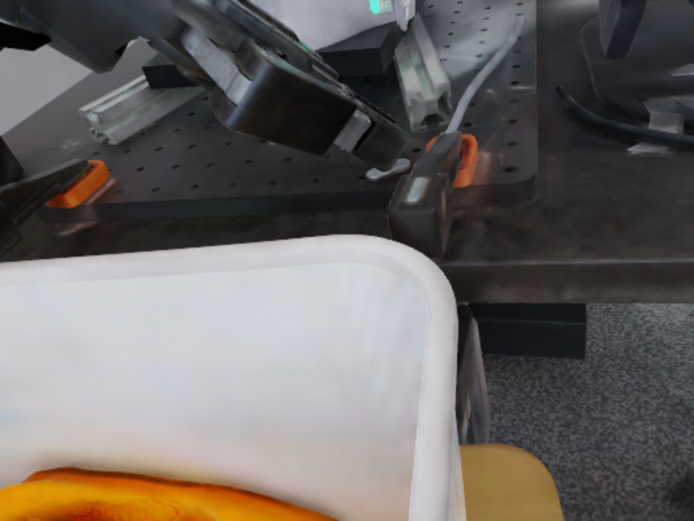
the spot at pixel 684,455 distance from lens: 0.933 meters.
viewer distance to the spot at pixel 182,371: 0.166 meters.
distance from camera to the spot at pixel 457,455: 0.132 meters.
